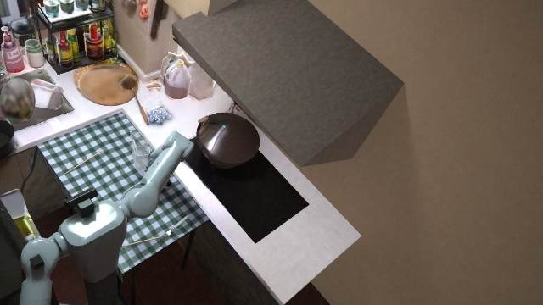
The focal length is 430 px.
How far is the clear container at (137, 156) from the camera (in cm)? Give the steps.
Physical size ≈ 21.4 cm
Opposite edges: (138, 132), (142, 171)
Size in the image = √((142 - 138)² + (171 - 132)²) = 39 px
Depth = focal length × physical size / size in the image = 430 × 21.4 / 39 = 235.9 cm
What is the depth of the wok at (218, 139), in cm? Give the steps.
Physical size ≈ 35.5 cm
Opposite edges: (196, 139), (259, 139)
Size in the image = 259 - 196 = 63 px
Depth = focal length × physical size / size in the image = 430 × 35.5 / 63 = 242.3 cm
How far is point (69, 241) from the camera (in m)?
1.50
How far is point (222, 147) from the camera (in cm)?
230.1
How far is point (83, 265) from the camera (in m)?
1.62
